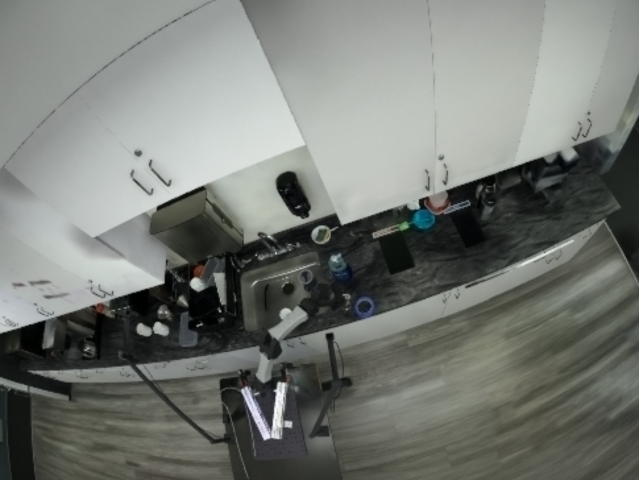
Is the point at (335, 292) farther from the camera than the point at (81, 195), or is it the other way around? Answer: point at (335, 292)
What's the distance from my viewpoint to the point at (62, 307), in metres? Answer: 1.50
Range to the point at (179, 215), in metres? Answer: 1.28
